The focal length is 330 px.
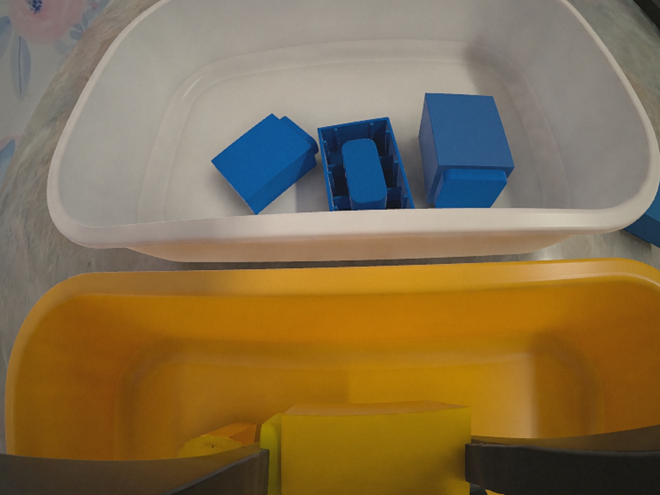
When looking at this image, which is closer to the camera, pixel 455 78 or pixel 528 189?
pixel 528 189

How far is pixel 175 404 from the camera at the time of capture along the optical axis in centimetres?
12.8

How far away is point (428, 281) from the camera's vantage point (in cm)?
7.0

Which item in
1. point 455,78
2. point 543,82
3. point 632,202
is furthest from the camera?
point 455,78

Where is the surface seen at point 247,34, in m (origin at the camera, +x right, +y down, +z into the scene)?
(-0.051, -0.133, 0.173)

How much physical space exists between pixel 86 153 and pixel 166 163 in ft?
0.181

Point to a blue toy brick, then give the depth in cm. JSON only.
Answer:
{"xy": [278, 146], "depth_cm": 14.7}

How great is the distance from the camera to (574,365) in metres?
0.111

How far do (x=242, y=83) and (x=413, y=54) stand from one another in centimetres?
10.9

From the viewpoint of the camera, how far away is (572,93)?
0.395ft

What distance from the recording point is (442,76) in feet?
0.563

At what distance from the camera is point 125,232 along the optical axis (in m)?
0.085

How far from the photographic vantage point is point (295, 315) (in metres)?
0.092

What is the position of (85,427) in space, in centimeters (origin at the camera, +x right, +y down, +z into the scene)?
(-10.6, 7.9, 10.3)

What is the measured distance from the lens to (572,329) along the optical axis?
0.104 meters

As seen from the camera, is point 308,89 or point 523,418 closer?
point 523,418

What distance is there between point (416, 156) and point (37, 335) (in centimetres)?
17.9

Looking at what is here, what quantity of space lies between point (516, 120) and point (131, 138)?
8.34 inches
